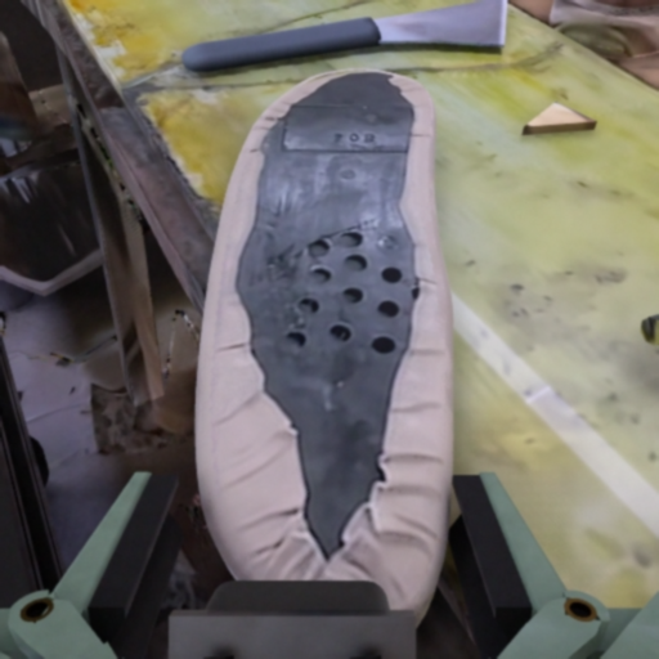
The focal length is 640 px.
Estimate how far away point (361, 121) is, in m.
0.29
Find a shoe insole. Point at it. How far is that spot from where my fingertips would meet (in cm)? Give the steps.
Where the fingertips would meet: at (316, 479), depth ~ 19.4 cm
Shoe insole: at (274, 397), depth ~ 19.6 cm
Ahead = object depth - fingertip depth = 19.6 - 19.4 = 0.2 cm
Right of the fingertips ~ -1.3 cm
Down from the fingertips ~ -2.5 cm
Total distance = sqrt(ahead**2 + right**2 + down**2) = sqrt(0.2**2 + (-1.3)**2 + (-2.5)**2) = 2.8 cm
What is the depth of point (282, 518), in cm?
17.1
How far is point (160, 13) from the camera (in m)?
0.42
